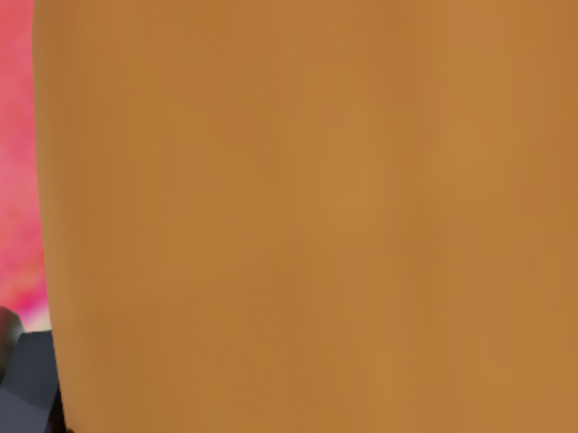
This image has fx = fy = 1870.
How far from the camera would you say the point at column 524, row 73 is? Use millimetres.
Estimated at 42 mm.
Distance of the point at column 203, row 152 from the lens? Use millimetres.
Roughly 47 mm from the viewpoint.
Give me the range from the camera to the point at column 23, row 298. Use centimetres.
Approximately 20.5 cm.
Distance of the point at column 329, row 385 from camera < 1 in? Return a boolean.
False
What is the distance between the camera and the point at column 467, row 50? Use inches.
I'd estimate 1.7 in.
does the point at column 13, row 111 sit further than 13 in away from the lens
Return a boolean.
False
